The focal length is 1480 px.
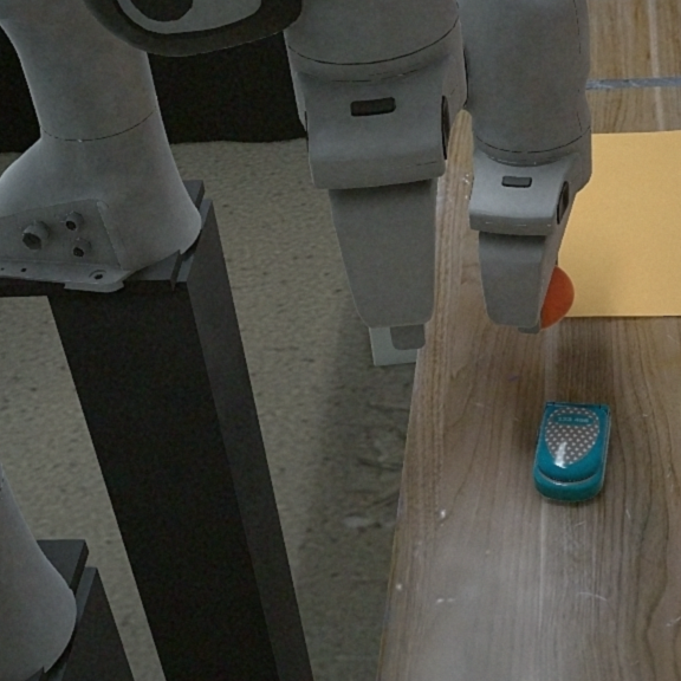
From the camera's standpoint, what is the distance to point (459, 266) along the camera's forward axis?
1358mm

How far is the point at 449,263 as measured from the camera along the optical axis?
4.476 ft

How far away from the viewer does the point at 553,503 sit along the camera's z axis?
1.110 meters

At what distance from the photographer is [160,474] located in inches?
61.58

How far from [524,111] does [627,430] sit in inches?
10.89

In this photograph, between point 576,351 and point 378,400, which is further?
point 378,400

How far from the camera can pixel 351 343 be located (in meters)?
2.689

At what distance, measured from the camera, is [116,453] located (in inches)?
61.07

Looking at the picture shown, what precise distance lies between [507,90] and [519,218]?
0.090 m

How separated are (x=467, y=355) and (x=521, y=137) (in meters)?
0.256

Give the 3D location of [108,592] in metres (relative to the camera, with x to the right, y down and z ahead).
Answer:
(-0.358, 0.389, 2.283)

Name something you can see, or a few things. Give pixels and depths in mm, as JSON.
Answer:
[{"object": "blue rounded box", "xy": [583, 460], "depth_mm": 1102}]

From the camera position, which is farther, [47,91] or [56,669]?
[47,91]

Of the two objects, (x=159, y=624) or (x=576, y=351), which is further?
(x=159, y=624)

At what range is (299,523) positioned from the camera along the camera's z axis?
2.349m

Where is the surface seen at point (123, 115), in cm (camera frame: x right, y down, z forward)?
(-19.4, -20.1, 132.4)

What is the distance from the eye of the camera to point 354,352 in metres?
2.667

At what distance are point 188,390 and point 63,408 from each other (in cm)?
121.3
